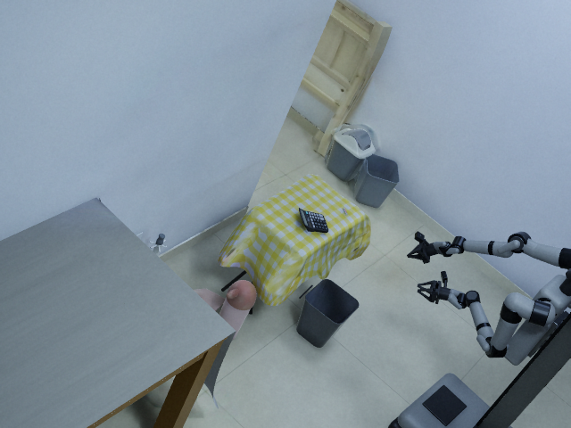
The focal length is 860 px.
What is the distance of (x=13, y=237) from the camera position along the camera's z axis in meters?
3.145

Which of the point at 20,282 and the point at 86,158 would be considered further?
the point at 86,158

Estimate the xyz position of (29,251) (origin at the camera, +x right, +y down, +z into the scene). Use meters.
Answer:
(-0.930, 0.135, 3.125)

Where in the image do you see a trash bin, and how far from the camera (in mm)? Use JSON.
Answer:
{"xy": [344, 142], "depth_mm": 5304}

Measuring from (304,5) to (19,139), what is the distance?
5.016 ft

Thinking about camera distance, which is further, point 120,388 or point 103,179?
point 103,179

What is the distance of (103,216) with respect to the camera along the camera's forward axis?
3386 mm

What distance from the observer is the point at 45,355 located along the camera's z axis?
2825mm

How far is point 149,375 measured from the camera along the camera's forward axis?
2.908 metres

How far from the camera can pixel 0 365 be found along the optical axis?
2740mm

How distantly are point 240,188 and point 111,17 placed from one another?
1.910 m

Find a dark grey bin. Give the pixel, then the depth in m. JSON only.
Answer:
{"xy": [318, 305], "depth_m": 4.450}

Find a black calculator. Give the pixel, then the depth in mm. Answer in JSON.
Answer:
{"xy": [318, 226], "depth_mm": 4033}

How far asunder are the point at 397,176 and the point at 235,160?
136.2cm

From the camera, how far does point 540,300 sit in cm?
344.0

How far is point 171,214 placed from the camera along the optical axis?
4124 mm

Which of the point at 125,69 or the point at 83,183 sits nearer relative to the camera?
the point at 125,69

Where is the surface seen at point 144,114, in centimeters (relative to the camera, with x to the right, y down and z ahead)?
(-54.5, -38.6, 333.5)

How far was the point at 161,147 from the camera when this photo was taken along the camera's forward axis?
360.9 centimetres

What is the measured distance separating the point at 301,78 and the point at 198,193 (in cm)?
76.5
